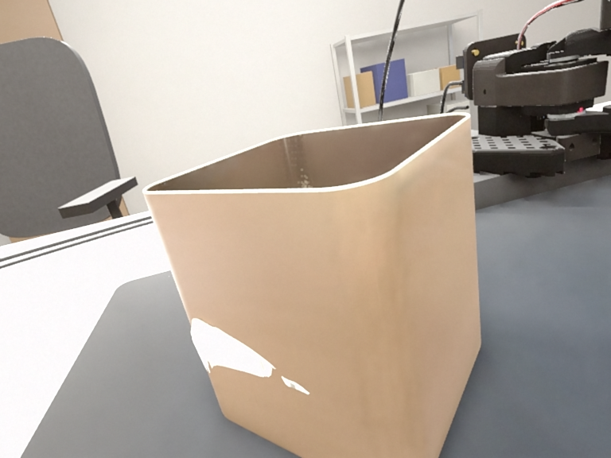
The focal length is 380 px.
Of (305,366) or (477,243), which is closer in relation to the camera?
(305,366)

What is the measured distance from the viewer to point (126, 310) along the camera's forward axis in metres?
0.216

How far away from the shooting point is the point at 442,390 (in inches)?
3.95

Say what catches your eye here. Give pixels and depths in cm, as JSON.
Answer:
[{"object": "brown box", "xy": [293, 247], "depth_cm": 7.7}]

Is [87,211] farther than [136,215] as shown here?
Yes

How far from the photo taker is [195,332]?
115mm

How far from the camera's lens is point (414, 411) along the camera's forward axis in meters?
0.086

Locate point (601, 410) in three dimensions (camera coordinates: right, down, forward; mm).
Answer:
(82, 50, 105)

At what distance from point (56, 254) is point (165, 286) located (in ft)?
0.622

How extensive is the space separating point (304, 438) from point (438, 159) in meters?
0.081

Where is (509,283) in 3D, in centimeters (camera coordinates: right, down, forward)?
(9.1, 2.4, 16.9)

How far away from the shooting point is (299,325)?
0.085 metres

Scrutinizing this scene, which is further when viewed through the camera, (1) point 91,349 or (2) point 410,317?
(1) point 91,349

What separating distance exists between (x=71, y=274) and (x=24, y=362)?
0.383 feet

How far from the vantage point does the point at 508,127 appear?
0.893 ft

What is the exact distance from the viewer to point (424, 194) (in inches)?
3.20

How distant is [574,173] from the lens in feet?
0.849

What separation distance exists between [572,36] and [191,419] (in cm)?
27.5
